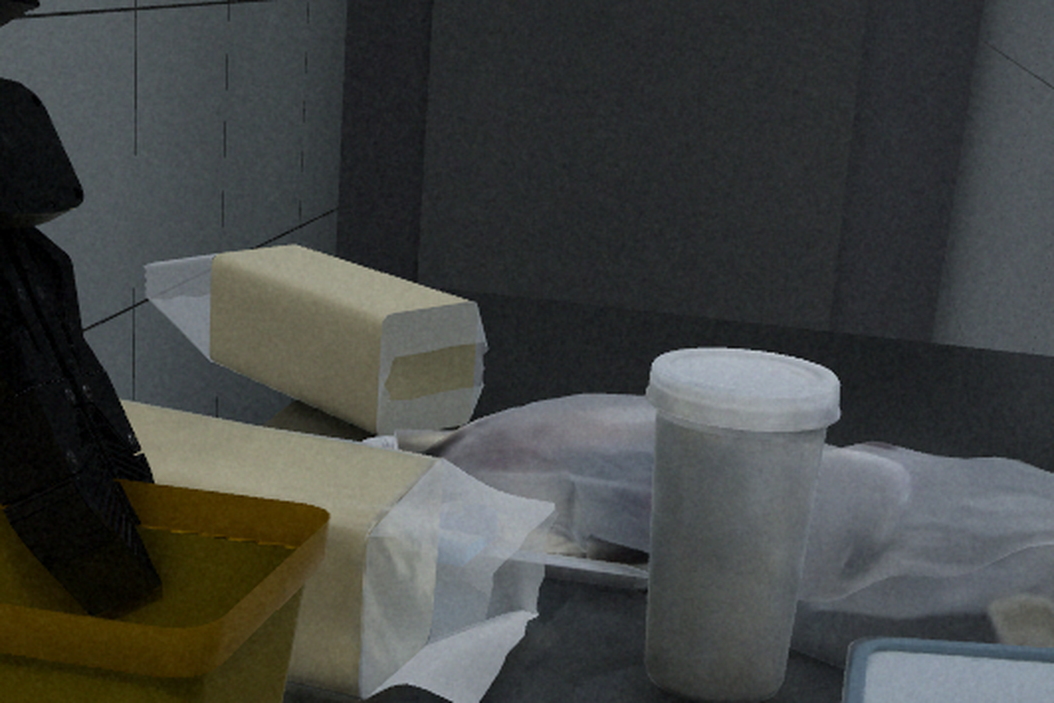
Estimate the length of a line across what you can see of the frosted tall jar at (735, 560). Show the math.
Physical size ≈ 6.5 cm
Opposite edges: (650, 552), (802, 568)
Size in pixels = √((802 - 650)² + (568 - 552)²) = 153 px
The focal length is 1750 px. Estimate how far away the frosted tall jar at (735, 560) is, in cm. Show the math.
Distance = focal length × physical size / size in pixels = 1750 × 6.5 / 153 = 74.3 cm
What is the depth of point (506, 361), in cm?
134.0
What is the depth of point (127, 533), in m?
0.552
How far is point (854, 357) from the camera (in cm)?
143.1
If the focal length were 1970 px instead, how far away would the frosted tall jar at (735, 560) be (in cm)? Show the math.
Distance = focal length × physical size / size in pixels = 1970 × 6.5 / 153 = 83.7 cm
